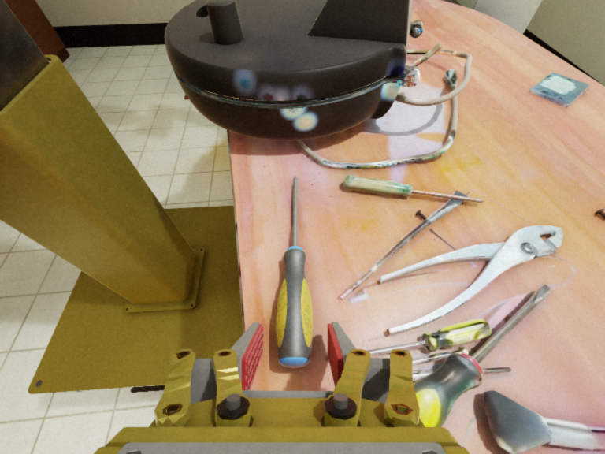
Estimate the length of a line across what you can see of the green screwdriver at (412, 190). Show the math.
True size ≈ 14.8 cm
Endpoints: (343, 181), (483, 200)
Size in the image = √((483 - 343)² + (200 - 181)²) = 141 px
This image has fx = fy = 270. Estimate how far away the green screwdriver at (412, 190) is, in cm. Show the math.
Depth = focal length × true size / size in the image = 270 × 14.8 / 141 = 28.3 cm
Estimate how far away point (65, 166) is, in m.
0.328
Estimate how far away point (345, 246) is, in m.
0.258
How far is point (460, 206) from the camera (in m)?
0.285
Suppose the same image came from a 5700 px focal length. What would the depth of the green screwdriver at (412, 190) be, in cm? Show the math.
Depth = focal length × true size / size in the image = 5700 × 14.8 / 141 = 598.3 cm
